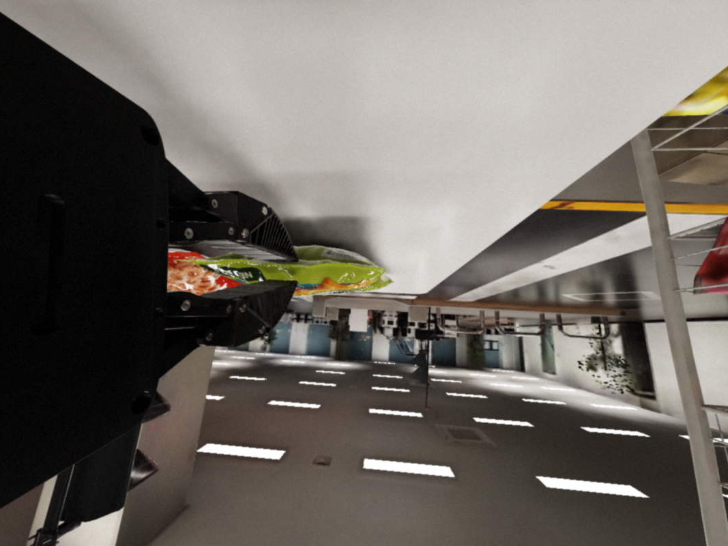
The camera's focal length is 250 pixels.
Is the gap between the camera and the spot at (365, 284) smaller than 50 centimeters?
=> Yes.
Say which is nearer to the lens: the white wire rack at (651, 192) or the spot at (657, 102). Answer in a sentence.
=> I'd say the spot at (657, 102).
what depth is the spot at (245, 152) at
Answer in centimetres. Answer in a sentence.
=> Its depth is about 13.9 centimeters.
